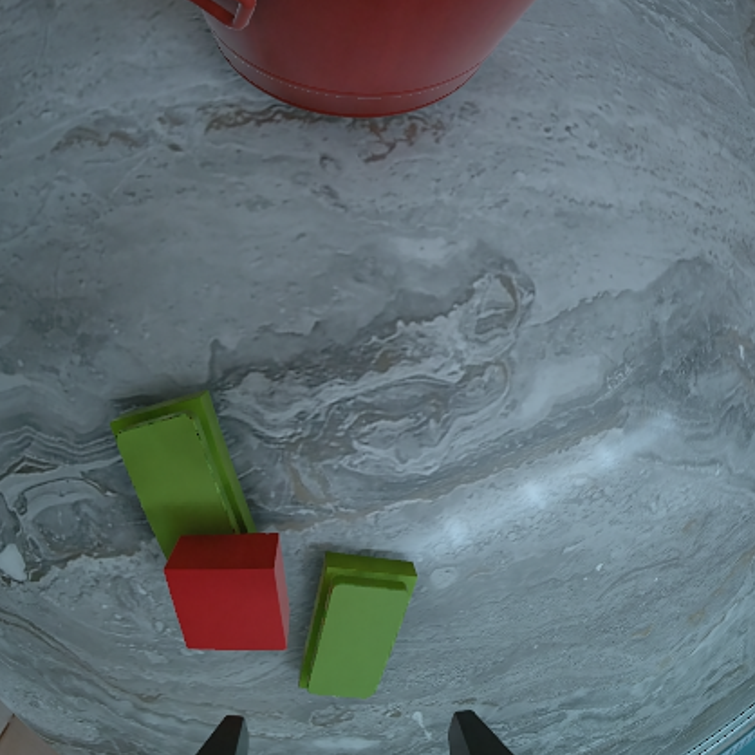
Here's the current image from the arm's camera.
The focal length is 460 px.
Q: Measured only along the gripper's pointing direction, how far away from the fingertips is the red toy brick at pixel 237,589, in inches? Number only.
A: 1.5
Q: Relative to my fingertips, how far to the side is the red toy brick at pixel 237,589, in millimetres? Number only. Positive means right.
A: -30
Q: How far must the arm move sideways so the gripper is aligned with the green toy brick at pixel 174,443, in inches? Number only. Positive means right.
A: -1.9
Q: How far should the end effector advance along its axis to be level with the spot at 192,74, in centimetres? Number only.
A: 7.3
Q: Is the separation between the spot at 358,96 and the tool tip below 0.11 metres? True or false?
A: False
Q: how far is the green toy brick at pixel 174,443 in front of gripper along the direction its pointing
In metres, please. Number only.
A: 0.058
